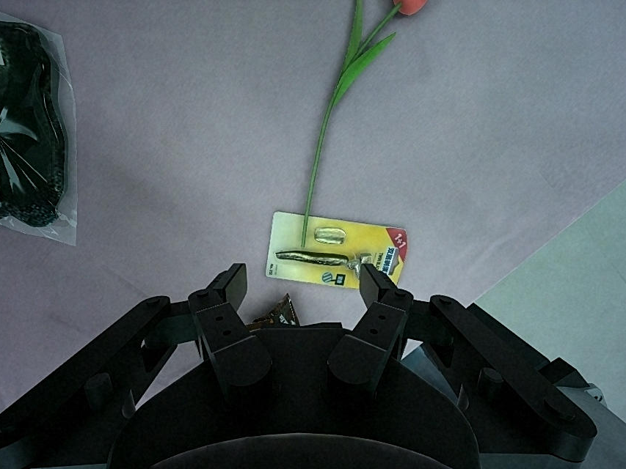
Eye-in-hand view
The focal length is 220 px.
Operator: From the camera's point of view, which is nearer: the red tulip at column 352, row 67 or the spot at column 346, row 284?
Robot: The closer one is the red tulip at column 352, row 67.
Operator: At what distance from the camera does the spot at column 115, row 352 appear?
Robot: That's 68 millimeters.
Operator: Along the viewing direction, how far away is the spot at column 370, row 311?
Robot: That's 83 millimeters.
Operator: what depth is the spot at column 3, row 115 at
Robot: Depth: 238 millimeters.
